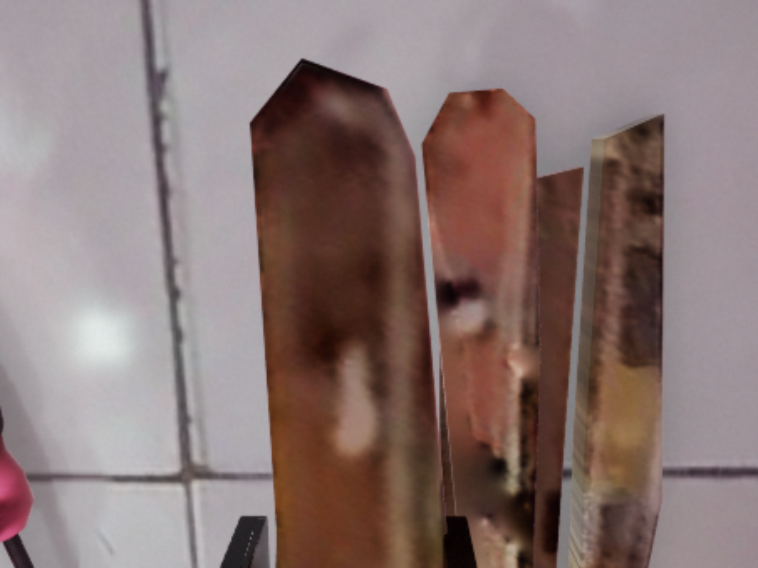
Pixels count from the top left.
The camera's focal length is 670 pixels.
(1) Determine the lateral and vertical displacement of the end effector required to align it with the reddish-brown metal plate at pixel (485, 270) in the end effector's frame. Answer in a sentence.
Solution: In the wrist camera view, aligning the jaws with the reddish-brown metal plate at pixel (485, 270) takes a move of 1.7 in right and 2.3 in up.
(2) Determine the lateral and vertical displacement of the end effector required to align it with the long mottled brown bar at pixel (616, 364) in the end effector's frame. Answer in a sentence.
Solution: In the wrist camera view, aligning the jaws with the long mottled brown bar at pixel (616, 364) takes a move of 3.8 in right and 0.8 in up.
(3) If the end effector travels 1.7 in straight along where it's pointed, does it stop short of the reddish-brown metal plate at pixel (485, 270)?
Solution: Yes.
